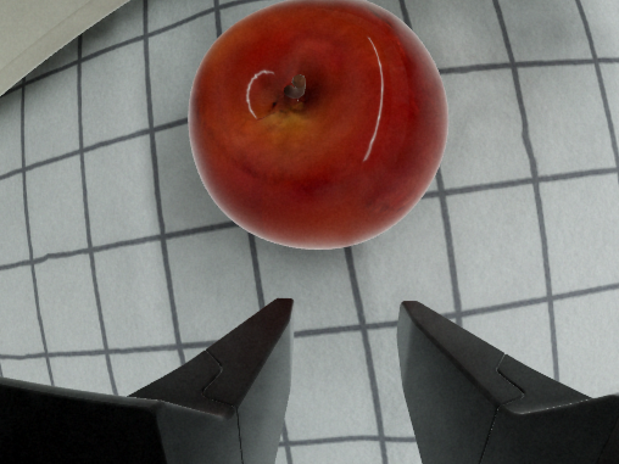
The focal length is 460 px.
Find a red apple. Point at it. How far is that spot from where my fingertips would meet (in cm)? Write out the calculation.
Where the fingertips would meet: at (346, 321), depth ≈ 10.9 cm
Red apple: at (334, 99), depth ≈ 10.9 cm
Forward = object depth − fingertip depth = 10.9 − 10.9 = 0.0 cm
Right of the fingertips ≈ -0.3 cm
Down from the fingertips ≈ -5.3 cm
Total distance = √(forward² + right² + down²) = √(0.0² + (-0.3)² + (-5.3)²) = 5.3 cm
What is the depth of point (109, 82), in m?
0.19
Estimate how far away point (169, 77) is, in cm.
18.8
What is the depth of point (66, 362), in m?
0.20
